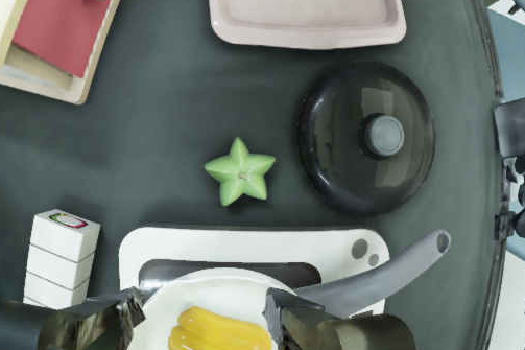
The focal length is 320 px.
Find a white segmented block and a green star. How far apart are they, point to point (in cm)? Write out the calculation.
White segmented block: pixel (41, 286), depth ≈ 18.9 cm
Green star: pixel (241, 177), depth ≈ 19.1 cm
Difference across the image ≈ 16.2 cm
Depth difference = 19.1 - 18.9 = 0.2 cm
Straight-line distance = √(difference across the image² + depth difference²) = √(16.2² + 0.2²) = 16.2 cm
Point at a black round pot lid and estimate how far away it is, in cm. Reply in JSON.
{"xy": [388, 161], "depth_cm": 20.7}
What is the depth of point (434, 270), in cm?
21.6
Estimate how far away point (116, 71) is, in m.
0.228
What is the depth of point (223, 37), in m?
0.213
